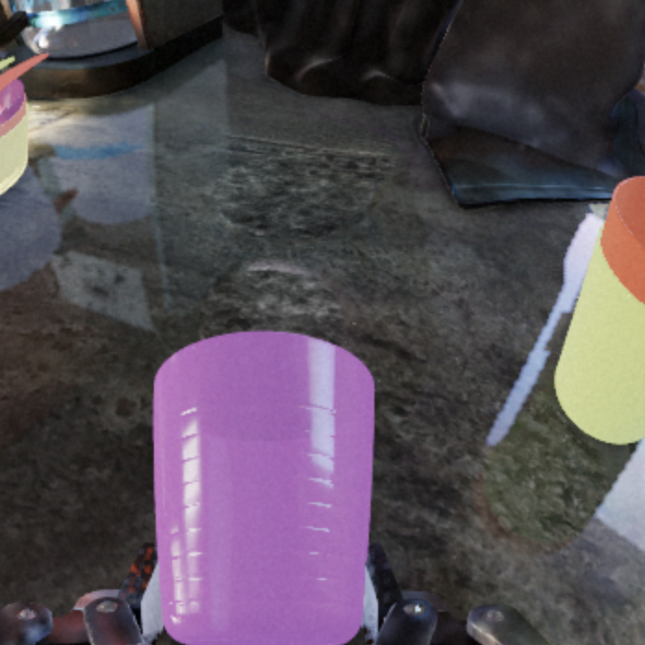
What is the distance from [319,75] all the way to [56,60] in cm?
26.4

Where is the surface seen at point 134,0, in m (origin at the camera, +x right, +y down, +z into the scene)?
(-0.165, -0.296, 0.441)

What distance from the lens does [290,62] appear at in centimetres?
50.7

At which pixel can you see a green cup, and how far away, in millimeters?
[612, 354], 202 millimeters

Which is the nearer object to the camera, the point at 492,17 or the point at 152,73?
the point at 492,17

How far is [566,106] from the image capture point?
1.219ft

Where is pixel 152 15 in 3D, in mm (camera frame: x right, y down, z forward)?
(-155, -293, 467)

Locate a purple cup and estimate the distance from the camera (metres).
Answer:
(288,499), 0.140 metres

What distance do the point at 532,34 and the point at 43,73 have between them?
1.435 ft

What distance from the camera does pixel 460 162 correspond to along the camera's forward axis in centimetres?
39.8

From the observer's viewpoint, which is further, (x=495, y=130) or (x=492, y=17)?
(x=495, y=130)

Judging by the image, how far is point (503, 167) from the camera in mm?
397

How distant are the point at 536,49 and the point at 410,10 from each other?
157 millimetres

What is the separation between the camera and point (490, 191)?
37.5 centimetres

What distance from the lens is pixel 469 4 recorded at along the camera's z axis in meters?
0.371

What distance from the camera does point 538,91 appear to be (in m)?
0.375

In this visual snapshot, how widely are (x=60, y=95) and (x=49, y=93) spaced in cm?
1.5

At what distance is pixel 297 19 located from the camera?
21.82 inches
